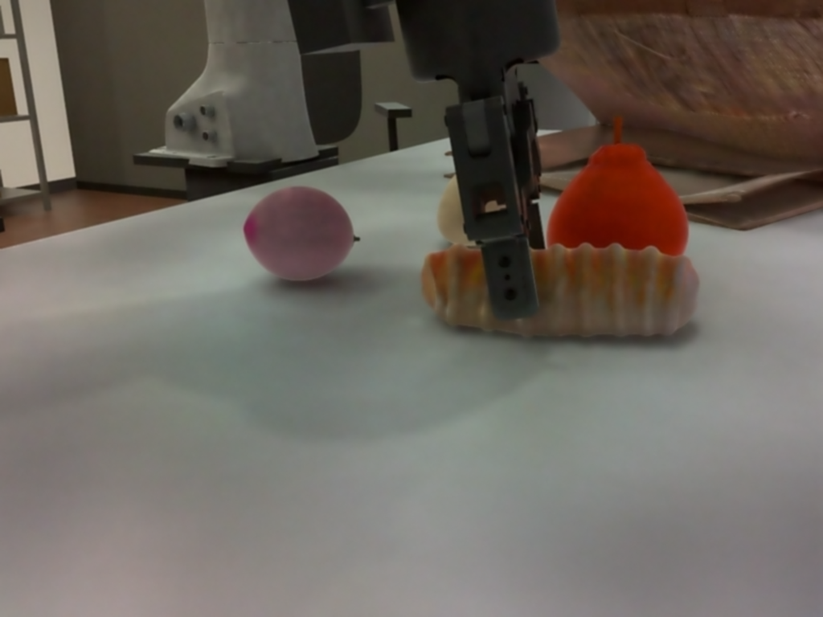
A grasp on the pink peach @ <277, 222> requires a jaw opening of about 62 millimeters.
